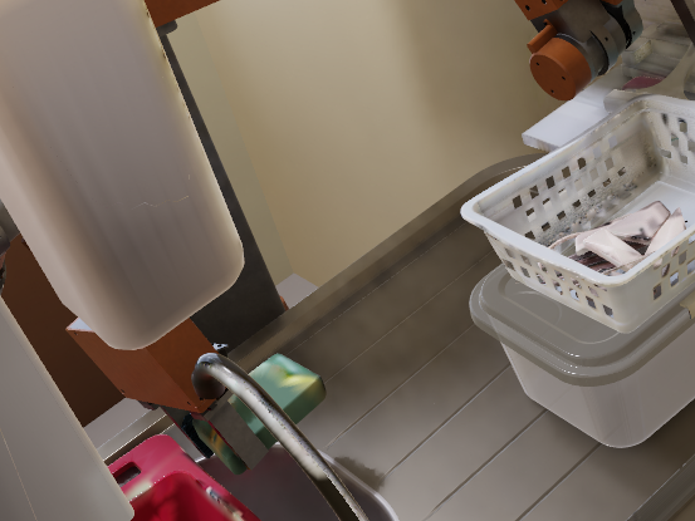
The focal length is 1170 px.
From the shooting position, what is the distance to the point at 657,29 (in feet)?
5.039

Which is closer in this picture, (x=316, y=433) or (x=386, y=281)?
(x=316, y=433)

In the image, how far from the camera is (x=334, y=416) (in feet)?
3.961

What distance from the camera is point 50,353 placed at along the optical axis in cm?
281.9

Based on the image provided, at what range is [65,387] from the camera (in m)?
2.873

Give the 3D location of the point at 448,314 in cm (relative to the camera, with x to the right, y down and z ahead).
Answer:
(11.0, 5.9, 128.3)

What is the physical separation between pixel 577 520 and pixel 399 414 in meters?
0.237

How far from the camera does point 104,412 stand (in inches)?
116.70

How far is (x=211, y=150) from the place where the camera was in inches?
50.97

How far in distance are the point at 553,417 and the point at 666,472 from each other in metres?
0.130

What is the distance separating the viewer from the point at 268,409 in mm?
812

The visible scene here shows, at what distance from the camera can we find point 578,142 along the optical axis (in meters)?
1.087

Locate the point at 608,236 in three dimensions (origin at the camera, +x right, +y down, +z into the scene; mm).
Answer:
(226, -21, 1009)

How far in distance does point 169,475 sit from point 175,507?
3.7 cm

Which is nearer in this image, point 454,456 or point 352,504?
point 352,504

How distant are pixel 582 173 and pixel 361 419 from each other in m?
0.333

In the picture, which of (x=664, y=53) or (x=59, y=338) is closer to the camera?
(x=664, y=53)
